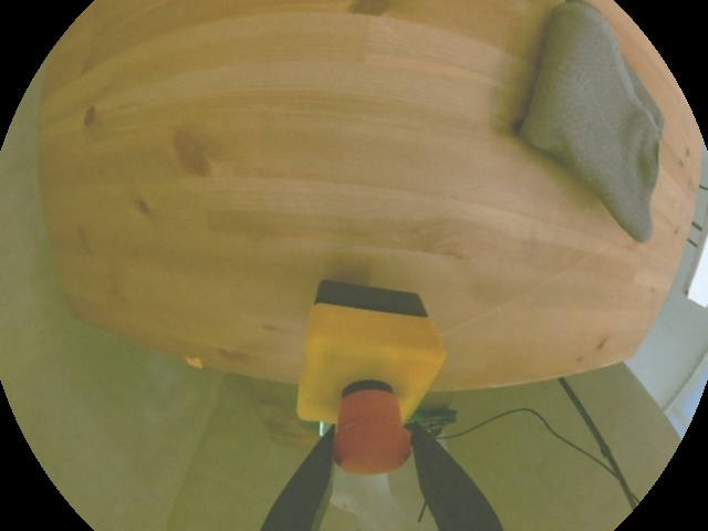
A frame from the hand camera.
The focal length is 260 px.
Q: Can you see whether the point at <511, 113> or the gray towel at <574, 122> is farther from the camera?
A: The point at <511, 113>
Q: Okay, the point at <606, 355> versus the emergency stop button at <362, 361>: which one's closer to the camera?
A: The emergency stop button at <362, 361>
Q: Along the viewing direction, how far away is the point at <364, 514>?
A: Approximately 25.2 centimeters
